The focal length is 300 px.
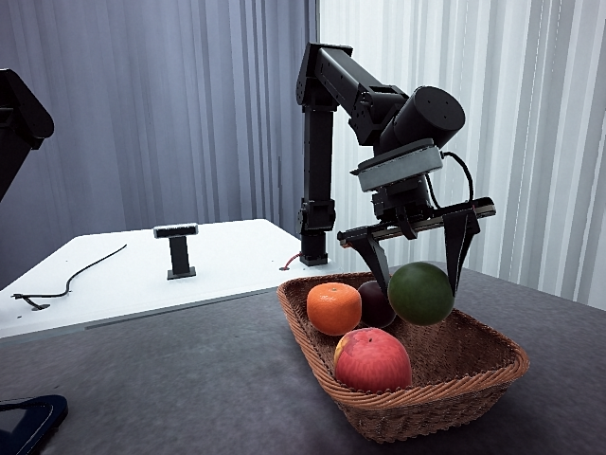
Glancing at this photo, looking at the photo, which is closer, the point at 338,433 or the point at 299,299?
the point at 338,433

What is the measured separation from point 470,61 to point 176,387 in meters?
1.715

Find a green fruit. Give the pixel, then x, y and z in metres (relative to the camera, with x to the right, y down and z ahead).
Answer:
(416, 297), at (0.109, 0.067, 0.287)

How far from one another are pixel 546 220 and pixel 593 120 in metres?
0.377

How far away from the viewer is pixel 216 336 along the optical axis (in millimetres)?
439

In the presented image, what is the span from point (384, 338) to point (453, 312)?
0.434 feet

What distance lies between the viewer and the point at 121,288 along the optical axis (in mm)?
606

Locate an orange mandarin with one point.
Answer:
[333, 313]

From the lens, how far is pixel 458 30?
1.432 m

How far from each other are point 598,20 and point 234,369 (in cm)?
152.4

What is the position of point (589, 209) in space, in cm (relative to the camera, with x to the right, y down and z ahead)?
(104.0, -6.7, 108.5)

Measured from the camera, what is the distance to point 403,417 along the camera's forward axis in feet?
0.776

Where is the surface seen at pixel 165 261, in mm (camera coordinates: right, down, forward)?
(-356, 87, 773)

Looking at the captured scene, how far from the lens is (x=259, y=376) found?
35.0cm

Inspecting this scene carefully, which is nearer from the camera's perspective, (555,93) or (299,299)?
(299,299)

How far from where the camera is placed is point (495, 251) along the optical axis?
1.384 metres

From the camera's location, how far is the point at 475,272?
67.8cm

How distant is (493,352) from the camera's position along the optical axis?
11.86 inches

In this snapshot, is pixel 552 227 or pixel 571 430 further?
pixel 552 227
